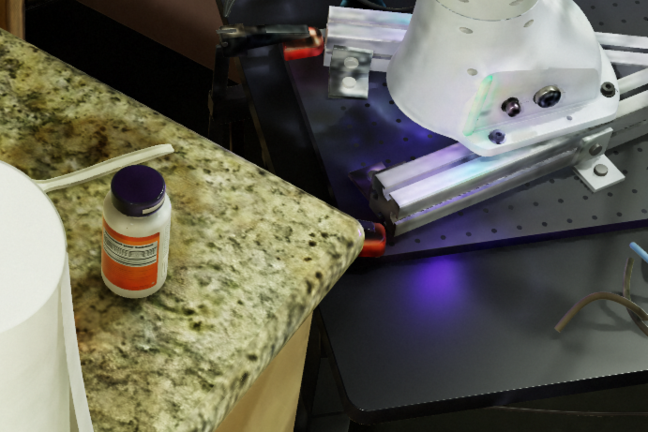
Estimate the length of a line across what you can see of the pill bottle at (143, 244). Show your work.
True size: about 4.9 cm
Opposite edges: (102, 243), (168, 245)
Apparent size = sqrt((168 - 102)^2 + (245 - 243)^2) = 66 px
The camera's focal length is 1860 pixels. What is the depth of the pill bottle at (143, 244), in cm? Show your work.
Distance from the camera = focal length * true size / apparent size = 1860 * 4.9 / 66 = 138.1 cm
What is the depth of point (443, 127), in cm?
175.6
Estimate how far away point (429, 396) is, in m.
1.629
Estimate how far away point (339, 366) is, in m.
1.648
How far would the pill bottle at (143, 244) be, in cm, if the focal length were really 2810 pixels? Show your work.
Distance from the camera = focal length * true size / apparent size = 2810 * 4.9 / 66 = 208.6 cm
